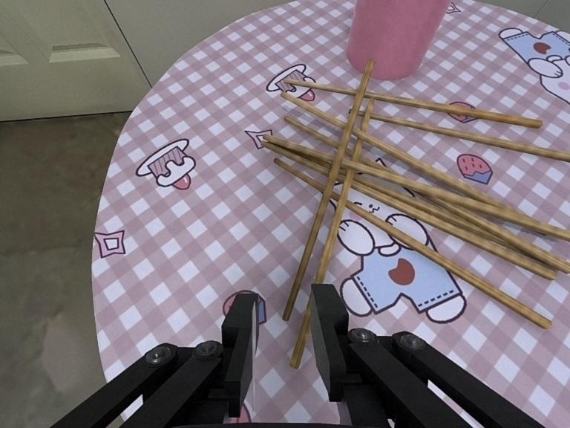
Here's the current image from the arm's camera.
Operator: Between the spot at (500, 241) and the spot at (351, 405), what's closest to the camera?
Robot: spot at (351, 405)
Operator: How far is it from the wooden chopstick at (359, 99) over to the spot at (417, 17)? [cm] Digits only.
Robot: 8.7
Operator: So which is further, the wooden chopstick at (359, 99) or the spot at (228, 378)?
Robot: wooden chopstick at (359, 99)
Operator: depth check: the spot at (250, 328) vs the spot at (381, 24), which is farther
Robot: spot at (381, 24)
